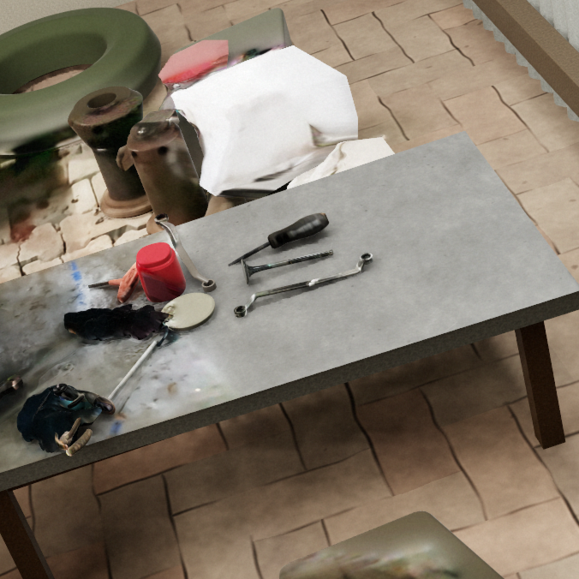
Q: Measure the width of the red can at (169, 277) from the image. In centimeters, please. Leave out the unit.
A: 7
Q: hey which is further back, the dark handled screwdriver at (310, 229) or the white sack at (271, 114)
A: white sack
